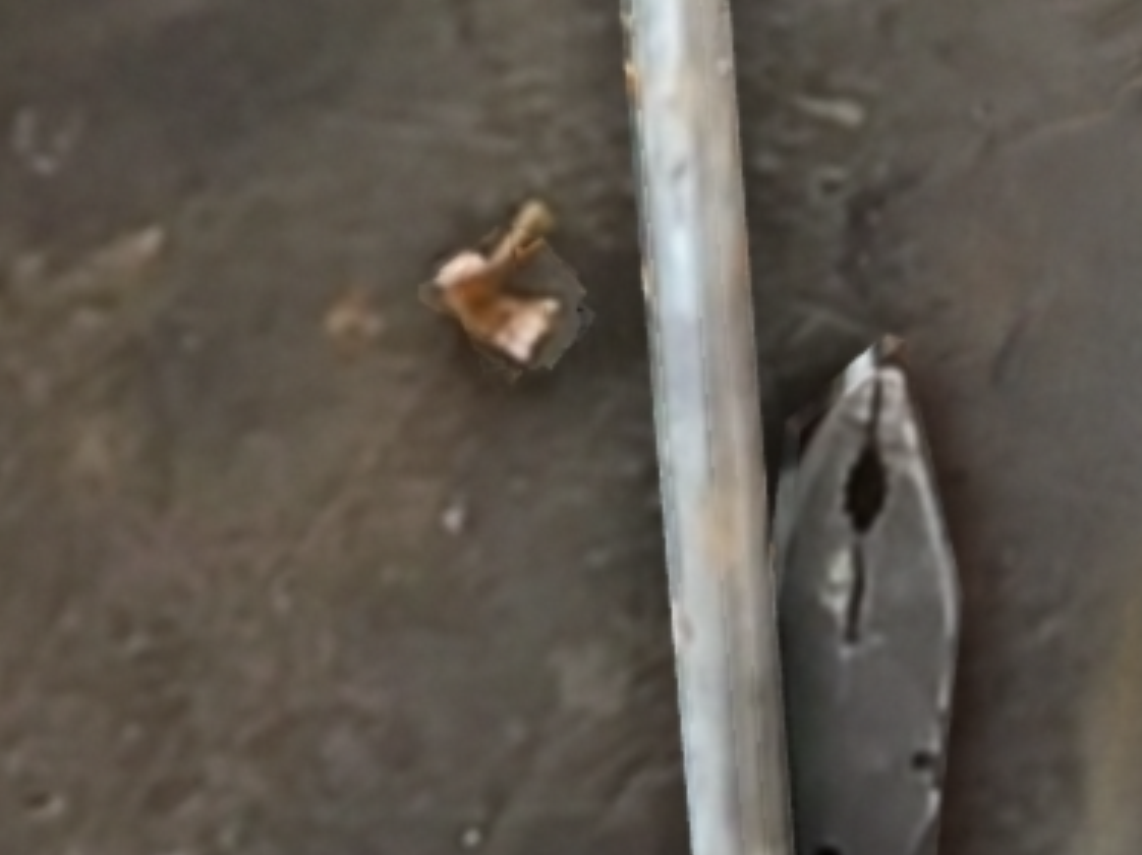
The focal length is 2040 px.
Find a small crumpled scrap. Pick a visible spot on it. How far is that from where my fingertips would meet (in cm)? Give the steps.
Where the fingertips would meet: pixel (676, 86), depth ≈ 13.6 cm
Small crumpled scrap: pixel (532, 319), depth ≈ 27.2 cm
Ahead = object depth - fingertip depth = 27.2 - 13.6 = 13.6 cm
Right of the fingertips ≈ -2.1 cm
Down from the fingertips ≈ 2.2 cm
Straight-line distance = √(ahead² + right² + down²) = √(13.6² + (-2.1)² + 2.2²) = 13.9 cm
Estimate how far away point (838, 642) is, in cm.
27.9
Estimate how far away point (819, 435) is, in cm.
27.7
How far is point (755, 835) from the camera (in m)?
0.259
